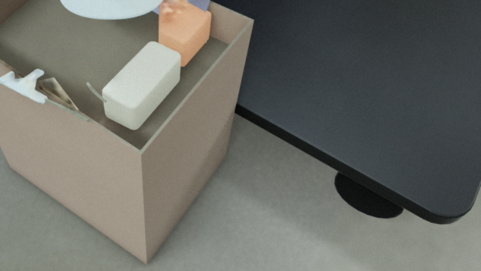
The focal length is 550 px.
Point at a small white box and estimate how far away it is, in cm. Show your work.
Position in the image: (122, 100)
Endpoints: (111, 119), (172, 49)
Apparent size = √((172 − 111)² + (119 − 49)²) = 93 px
Actual size ≈ 11.1 cm
Distance from the camera = focal length × actual size / apparent size = 550 × 11.1 / 93 = 65.6 cm
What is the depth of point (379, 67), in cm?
90.7
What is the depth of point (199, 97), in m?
0.653
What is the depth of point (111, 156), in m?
0.626
